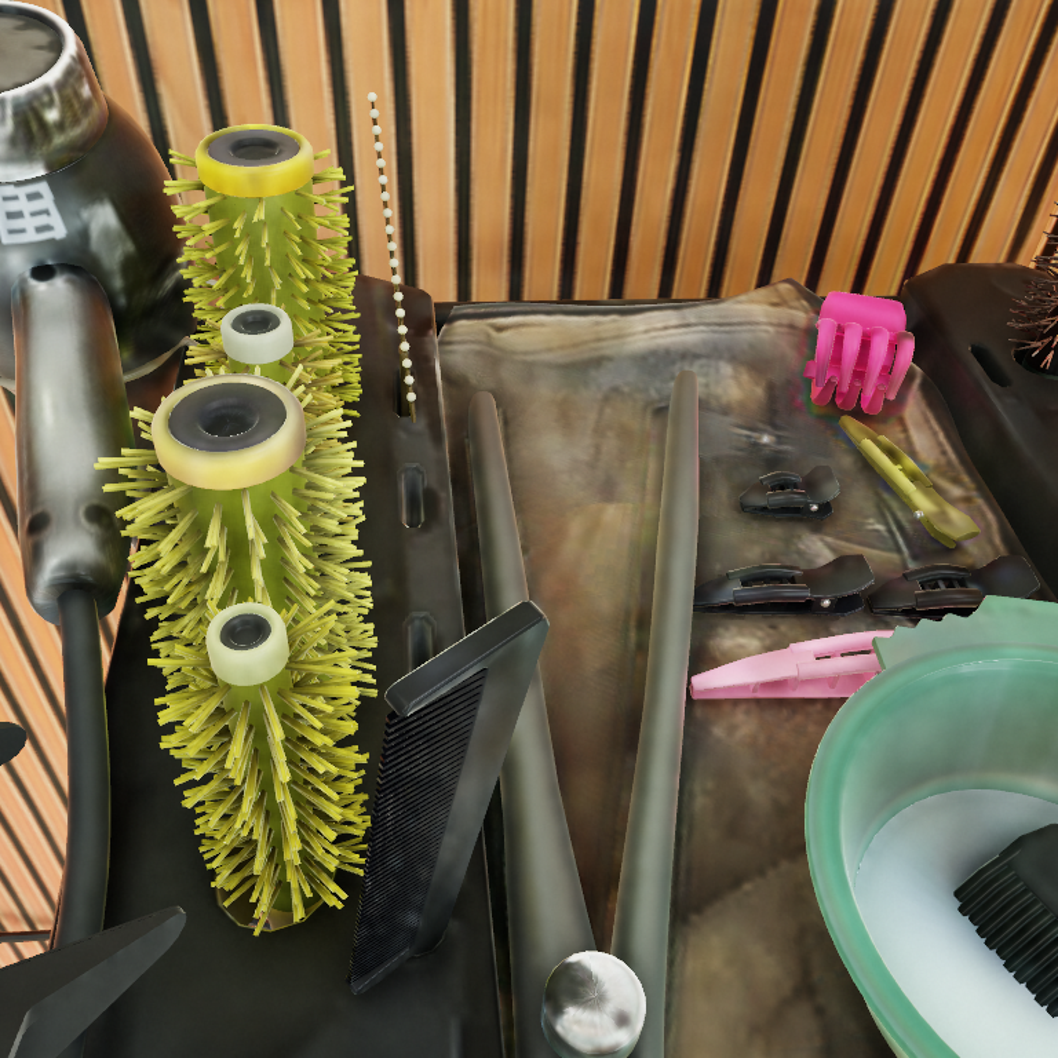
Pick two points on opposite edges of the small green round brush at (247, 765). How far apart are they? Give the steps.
Physical size ≈ 3.5 cm
Edge pixels: (182, 775), (358, 748)
Size in pixels = √((358 − 182)² + (775 − 748)²) = 178 px
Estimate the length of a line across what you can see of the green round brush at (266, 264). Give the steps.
Physical size ≈ 5.0 cm
Edge pixels: (189, 268), (355, 260)
Size in pixels = √((355 − 189)² + (268 − 260)²) = 166 px
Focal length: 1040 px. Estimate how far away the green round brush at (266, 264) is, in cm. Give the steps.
Distance from the camera = focal length × physical size / size in pixels = 1040 × 5.0 / 166 = 31.3 cm
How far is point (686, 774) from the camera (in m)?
0.30
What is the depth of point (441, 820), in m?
0.17
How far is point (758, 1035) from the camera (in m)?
0.25
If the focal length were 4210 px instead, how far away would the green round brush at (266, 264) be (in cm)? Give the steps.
Distance from the camera = focal length × physical size / size in pixels = 4210 × 5.0 / 166 = 126.8 cm
